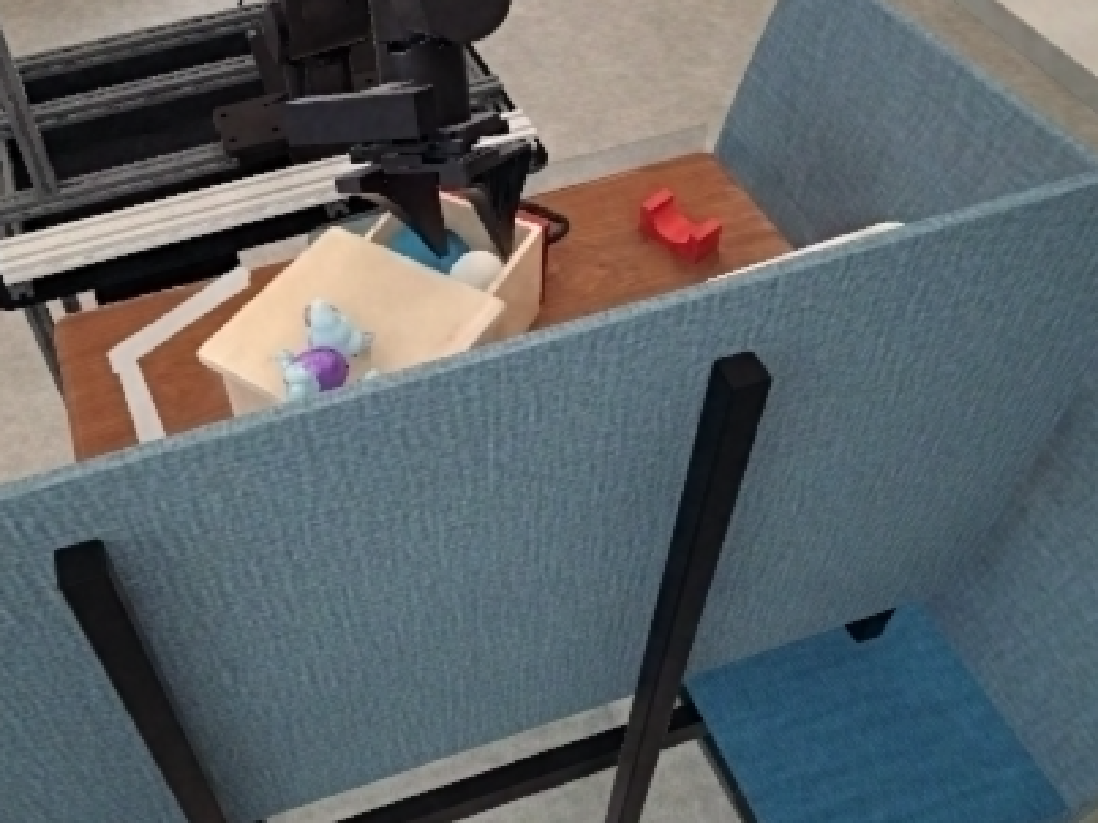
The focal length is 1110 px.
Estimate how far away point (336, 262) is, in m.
0.775
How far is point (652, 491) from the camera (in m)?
0.588
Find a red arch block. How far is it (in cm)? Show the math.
Pixel: (690, 238)
Edges: (643, 203), (716, 249)
Span in the image = sqrt((716 - 643)^2 + (249 - 203)^2) = 86 px
Actual span ≈ 6.9 cm
Distance = focal length * actual span / span in the image = 1110 * 6.9 / 86 = 89.1 cm
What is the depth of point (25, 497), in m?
0.442
